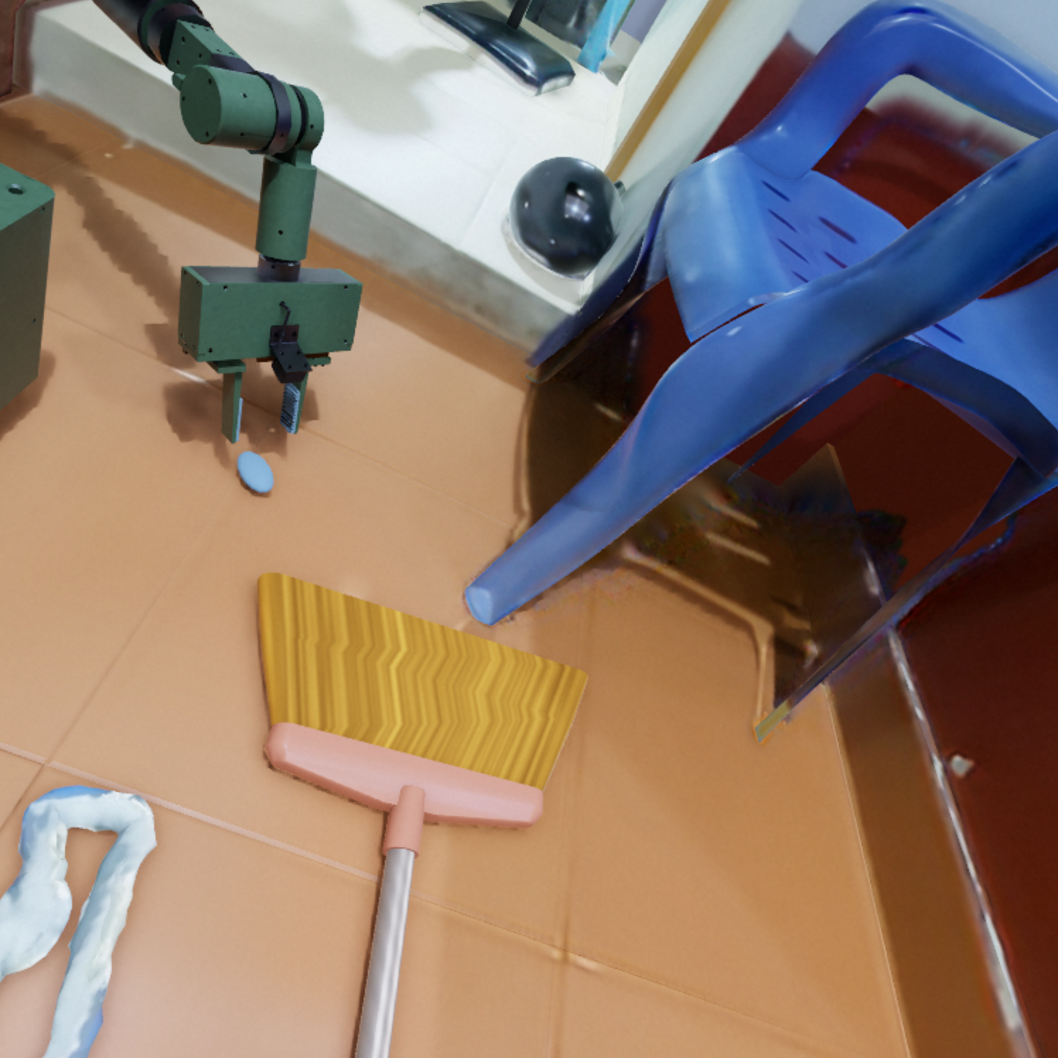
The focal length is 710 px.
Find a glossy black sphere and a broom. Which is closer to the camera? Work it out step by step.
Glossy black sphere: at (579, 207), depth ~ 106.8 cm
Broom: at (347, 681), depth ~ 59.8 cm
Depths: 59.8 < 106.8
Answer: broom
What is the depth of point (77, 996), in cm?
40.7
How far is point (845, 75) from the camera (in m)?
0.774
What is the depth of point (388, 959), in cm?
48.5
